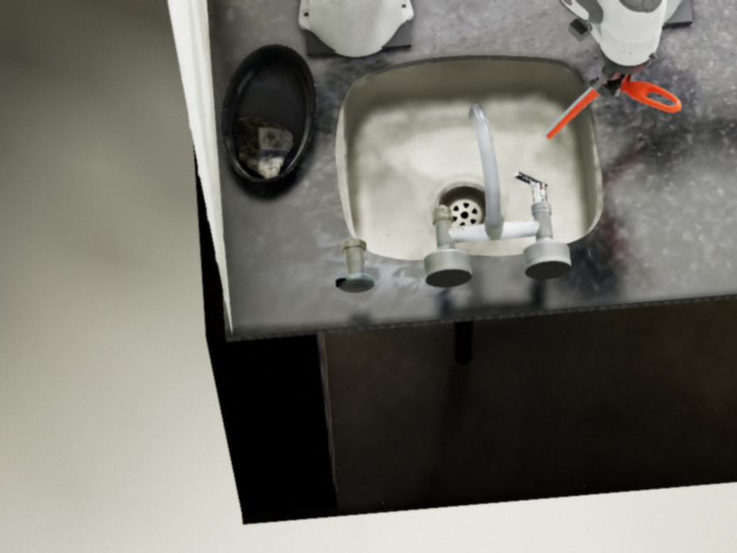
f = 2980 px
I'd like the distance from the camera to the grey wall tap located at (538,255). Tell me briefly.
Depth: 4.50 meters.
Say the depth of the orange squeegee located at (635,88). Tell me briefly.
Looks like 4.49 meters.
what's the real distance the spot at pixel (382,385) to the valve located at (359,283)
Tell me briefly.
They're about 1.08 meters apart.
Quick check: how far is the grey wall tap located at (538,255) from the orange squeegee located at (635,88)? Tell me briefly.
I get 0.29 meters.
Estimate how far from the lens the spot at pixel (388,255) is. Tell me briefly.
It's 4.93 meters away.
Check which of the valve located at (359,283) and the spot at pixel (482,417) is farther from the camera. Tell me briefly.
The spot at pixel (482,417), it's more distant.
